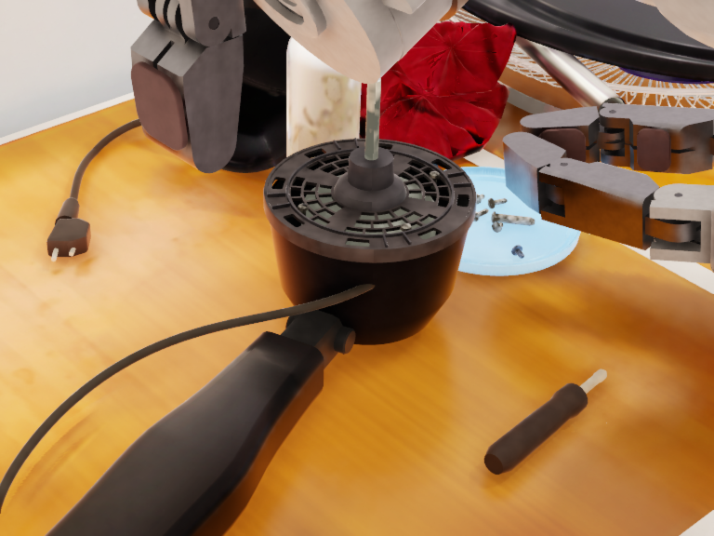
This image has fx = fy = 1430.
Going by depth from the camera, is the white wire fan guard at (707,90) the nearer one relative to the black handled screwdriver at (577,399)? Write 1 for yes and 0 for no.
0
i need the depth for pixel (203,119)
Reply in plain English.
Roughly 0.531 m from the viewpoint.
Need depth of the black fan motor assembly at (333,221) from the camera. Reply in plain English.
Around 0.830 m.
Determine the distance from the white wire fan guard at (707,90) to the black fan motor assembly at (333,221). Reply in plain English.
Close to 0.359 m.
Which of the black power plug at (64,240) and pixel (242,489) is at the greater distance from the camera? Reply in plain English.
The black power plug at (64,240).
